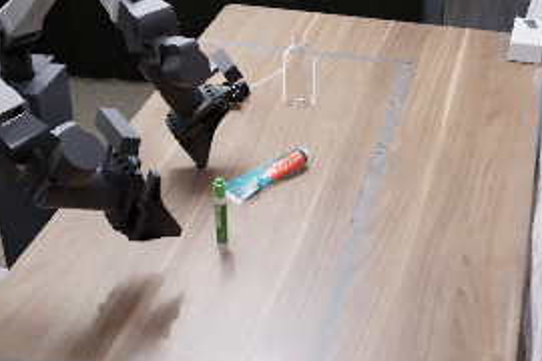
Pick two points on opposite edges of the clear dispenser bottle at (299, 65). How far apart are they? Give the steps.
Physical size ≈ 14.0 cm
Endpoints: (299, 32), (299, 109)
Size in the image = 109 - 32 = 77 px
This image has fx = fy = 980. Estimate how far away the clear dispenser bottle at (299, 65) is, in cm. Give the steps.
Distance = focal length · physical size / size in the image = 980 · 14.0 / 77 = 178.2 cm
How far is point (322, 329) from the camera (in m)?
1.313
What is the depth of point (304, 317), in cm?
133.3
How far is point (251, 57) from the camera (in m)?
2.017
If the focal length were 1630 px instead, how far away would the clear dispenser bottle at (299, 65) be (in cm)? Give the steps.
Distance = focal length · physical size / size in the image = 1630 · 14.0 / 77 = 296.4 cm
